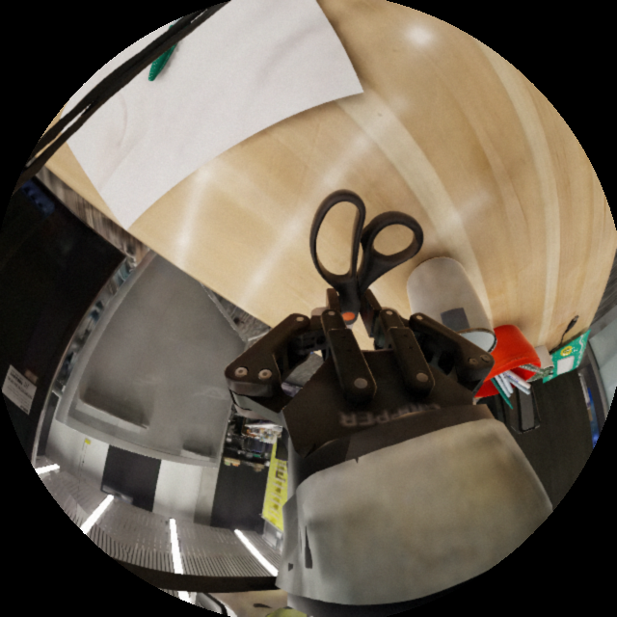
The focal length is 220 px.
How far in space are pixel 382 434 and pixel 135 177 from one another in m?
0.28

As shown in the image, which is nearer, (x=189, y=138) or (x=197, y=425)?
(x=189, y=138)

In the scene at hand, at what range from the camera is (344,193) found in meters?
0.10

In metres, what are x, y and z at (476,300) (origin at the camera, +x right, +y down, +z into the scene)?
(0.140, -0.007, 0.145)

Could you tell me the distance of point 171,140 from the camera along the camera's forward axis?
0.406 ft

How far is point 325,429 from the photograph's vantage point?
2.47 inches

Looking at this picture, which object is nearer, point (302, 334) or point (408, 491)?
point (408, 491)

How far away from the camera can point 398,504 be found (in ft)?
0.08

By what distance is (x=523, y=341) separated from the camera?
21.1 centimetres

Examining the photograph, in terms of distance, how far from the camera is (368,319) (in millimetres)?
144

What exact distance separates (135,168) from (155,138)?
44mm

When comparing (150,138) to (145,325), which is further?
(145,325)

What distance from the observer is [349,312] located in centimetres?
17.0

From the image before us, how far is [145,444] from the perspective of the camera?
2.394 feet

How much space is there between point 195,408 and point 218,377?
32.2 cm

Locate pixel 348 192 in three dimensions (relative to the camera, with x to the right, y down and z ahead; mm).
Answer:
(20, -57, 96)

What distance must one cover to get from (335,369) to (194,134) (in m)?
0.20
